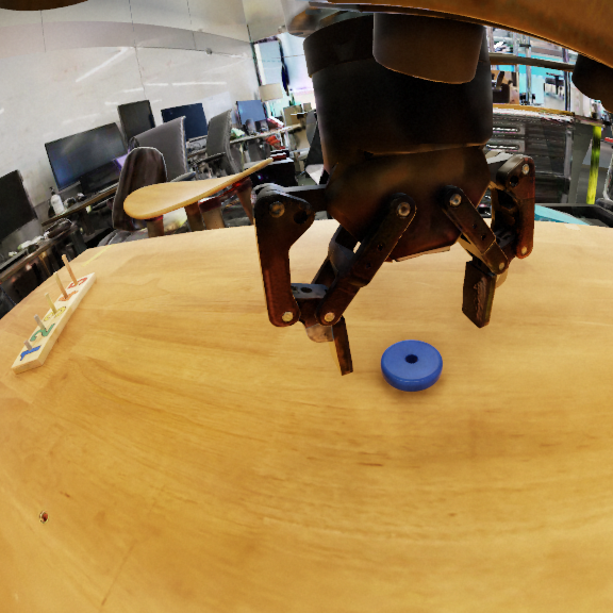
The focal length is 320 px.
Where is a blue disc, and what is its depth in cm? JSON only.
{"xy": [400, 359], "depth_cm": 18.8}
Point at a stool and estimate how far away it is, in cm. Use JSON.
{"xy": [178, 197], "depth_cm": 67.4}
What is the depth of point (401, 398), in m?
0.177
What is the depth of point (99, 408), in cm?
19.7
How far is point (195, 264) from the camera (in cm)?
38.5
